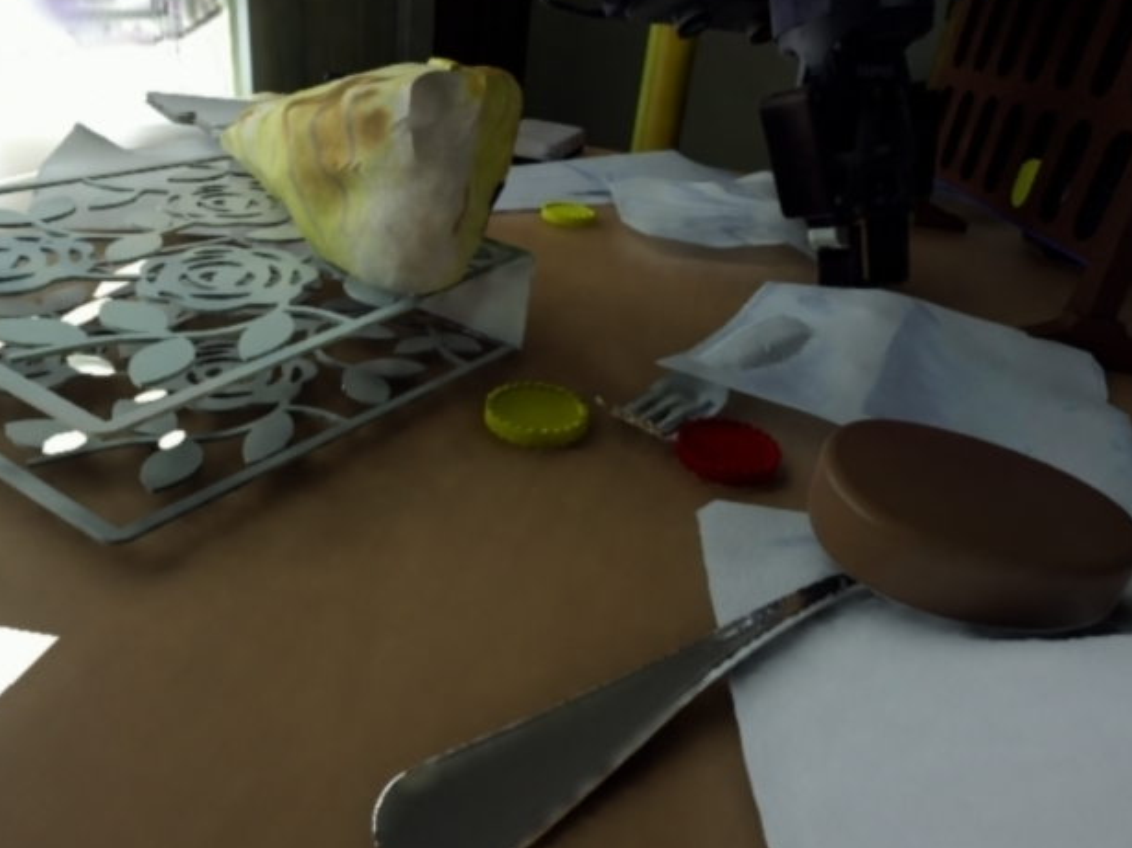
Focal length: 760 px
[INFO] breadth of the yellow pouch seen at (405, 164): 5.9 centimeters
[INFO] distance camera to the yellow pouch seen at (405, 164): 19.2 centimeters
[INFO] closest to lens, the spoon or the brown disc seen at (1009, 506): the spoon
